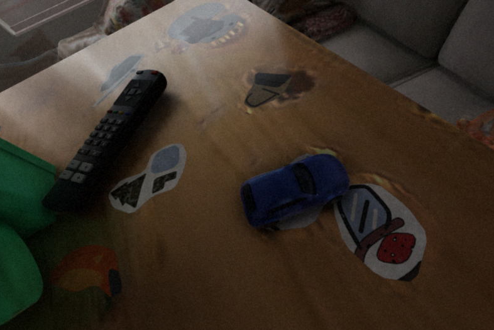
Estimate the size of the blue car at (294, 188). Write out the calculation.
True size ≈ 6.6 cm
Opposite edges: (243, 208), (346, 170)
Size in pixels = √((346 − 243)² + (208 − 170)²) = 110 px
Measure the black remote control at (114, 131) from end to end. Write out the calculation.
True size ≈ 15.2 cm
Opposite edges: (57, 211), (158, 71)
Size in pixels = √((158 − 57)² + (211 − 71)²) = 173 px
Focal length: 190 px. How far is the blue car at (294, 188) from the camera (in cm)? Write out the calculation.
Distance from the camera = focal length × true size / size in pixels = 190 × 6.6 / 110 = 11.4 cm
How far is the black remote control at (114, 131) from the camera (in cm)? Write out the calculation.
Distance from the camera = focal length × true size / size in pixels = 190 × 15.2 / 173 = 16.7 cm
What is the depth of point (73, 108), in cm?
22.9
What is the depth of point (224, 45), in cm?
22.7
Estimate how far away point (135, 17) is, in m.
0.945
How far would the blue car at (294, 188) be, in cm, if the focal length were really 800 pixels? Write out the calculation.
Distance from the camera = focal length × true size / size in pixels = 800 × 6.6 / 110 = 48.0 cm
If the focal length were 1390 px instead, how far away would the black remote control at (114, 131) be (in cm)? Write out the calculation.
Distance from the camera = focal length × true size / size in pixels = 1390 × 15.2 / 173 = 122.1 cm
